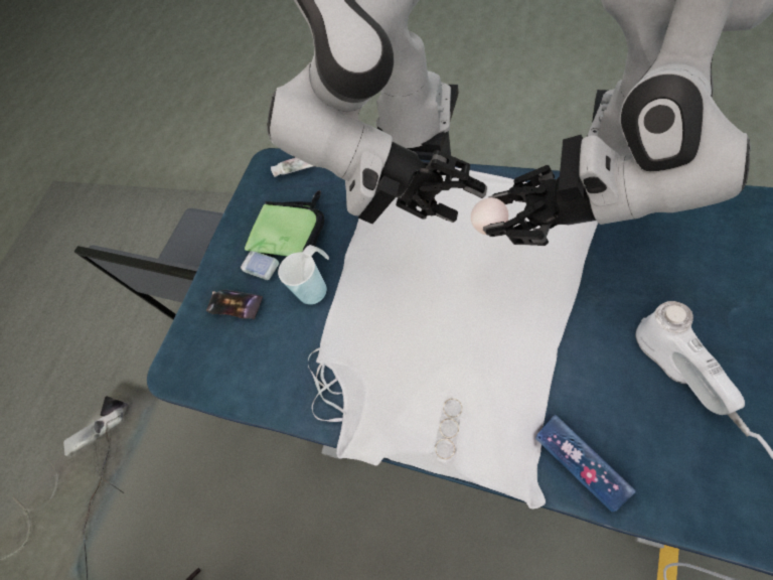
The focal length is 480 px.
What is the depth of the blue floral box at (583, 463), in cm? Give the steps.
Actual size ≈ 5.2 cm
Edges: (573, 475), (595, 452)
Size in pixels = sqrt((595 - 573)^2 + (475 - 452)^2) = 32 px
Distance from the camera = focal length * actual size / size in pixels = 480 * 5.2 / 32 = 78.0 cm
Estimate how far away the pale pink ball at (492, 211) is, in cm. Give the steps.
Actual size ≈ 5.9 cm
Edges: (472, 224), (504, 204)
Size in pixels = sqrt((504 - 472)^2 + (224 - 204)^2) = 38 px
Distance from the camera = focal length * actual size / size in pixels = 480 * 5.9 / 38 = 74.5 cm
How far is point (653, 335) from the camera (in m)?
0.807
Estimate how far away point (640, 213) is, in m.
0.646
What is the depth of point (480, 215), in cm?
77.4
